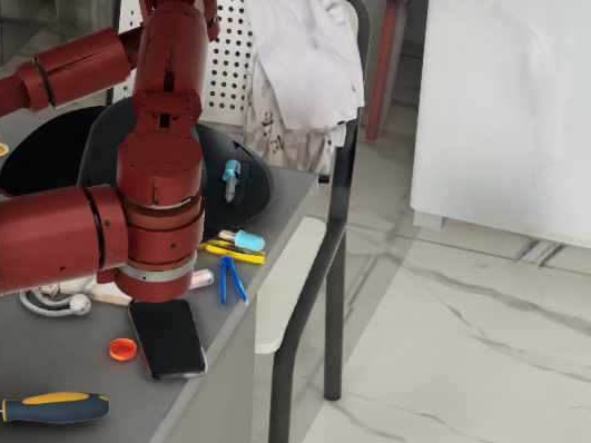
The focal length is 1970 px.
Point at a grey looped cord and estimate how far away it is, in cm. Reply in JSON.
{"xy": [79, 303], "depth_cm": 258.2}
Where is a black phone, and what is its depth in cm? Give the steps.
Position in the image: (161, 343)
Edge pixels: (141, 347), (198, 331)
Span in the image = √((198 − 141)² + (347 − 331)²) = 59 px
Actual span ≈ 8.0 cm
Depth = focal length × actual span ÷ span in the image = 1970 × 8.0 ÷ 59 = 267.1 cm
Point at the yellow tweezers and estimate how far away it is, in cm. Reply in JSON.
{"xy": [205, 246], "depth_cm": 272.4}
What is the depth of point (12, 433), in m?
2.40
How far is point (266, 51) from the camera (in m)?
3.30
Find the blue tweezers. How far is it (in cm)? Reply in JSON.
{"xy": [228, 262], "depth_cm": 268.6}
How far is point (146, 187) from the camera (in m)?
1.93
